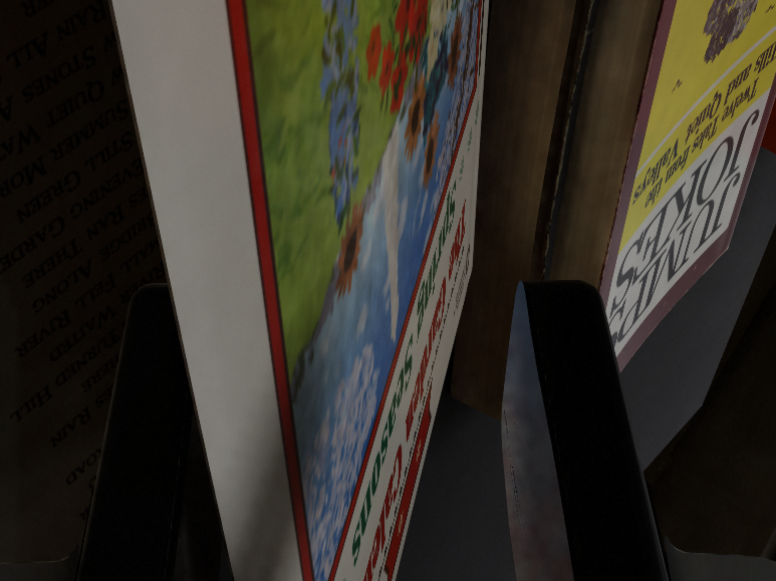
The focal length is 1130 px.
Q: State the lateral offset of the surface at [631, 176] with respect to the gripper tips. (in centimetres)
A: 5.8 cm right.
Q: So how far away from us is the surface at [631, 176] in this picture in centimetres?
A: 23.7 cm.
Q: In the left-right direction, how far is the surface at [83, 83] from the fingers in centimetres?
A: 3.2 cm left.
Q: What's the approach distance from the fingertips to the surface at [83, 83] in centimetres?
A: 3.5 cm.
